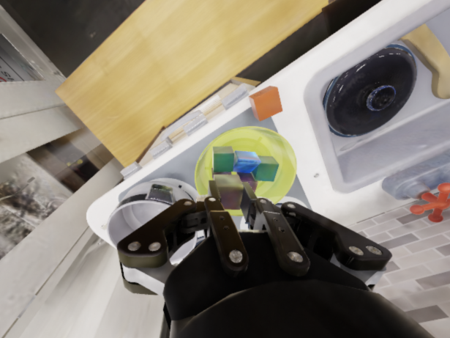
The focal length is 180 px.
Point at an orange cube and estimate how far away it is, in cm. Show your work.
Position in the image: (262, 106)
Opposite edges: (260, 90), (272, 115)
Size in the image = sqrt((272 - 260)**2 + (115 - 90)**2) = 28 px
Real size ~ 3.2 cm
Depth = focal length * real size / size in the image = 180 * 3.2 / 28 = 20.6 cm
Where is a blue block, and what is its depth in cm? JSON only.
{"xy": [246, 158], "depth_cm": 21.8}
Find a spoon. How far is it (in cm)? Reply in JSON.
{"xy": [437, 61], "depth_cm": 24.0}
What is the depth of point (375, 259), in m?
0.083
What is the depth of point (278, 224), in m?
0.097
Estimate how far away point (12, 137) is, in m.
0.586
